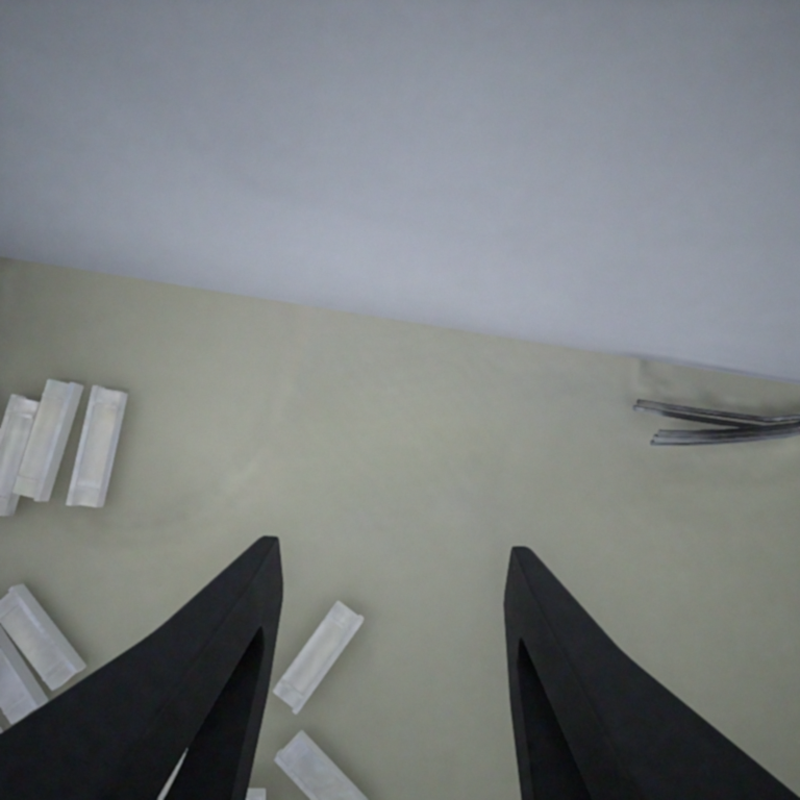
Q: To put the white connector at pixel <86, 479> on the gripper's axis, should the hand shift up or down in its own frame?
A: down
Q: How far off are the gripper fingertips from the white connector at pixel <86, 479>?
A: 93 mm
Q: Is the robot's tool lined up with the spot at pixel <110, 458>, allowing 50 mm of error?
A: no
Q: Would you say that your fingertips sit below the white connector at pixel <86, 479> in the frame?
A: yes
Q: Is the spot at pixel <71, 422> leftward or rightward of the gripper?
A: left
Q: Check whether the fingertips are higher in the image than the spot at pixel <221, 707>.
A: yes
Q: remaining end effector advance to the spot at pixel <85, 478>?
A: 45 mm
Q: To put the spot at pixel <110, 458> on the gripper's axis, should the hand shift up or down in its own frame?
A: down
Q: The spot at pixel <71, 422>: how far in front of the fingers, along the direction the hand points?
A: 56 mm
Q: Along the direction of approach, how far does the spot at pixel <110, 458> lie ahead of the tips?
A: 50 mm
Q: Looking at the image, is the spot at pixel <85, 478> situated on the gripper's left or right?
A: left
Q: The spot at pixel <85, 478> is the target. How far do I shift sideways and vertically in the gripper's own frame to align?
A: left: 80 mm, down: 16 mm
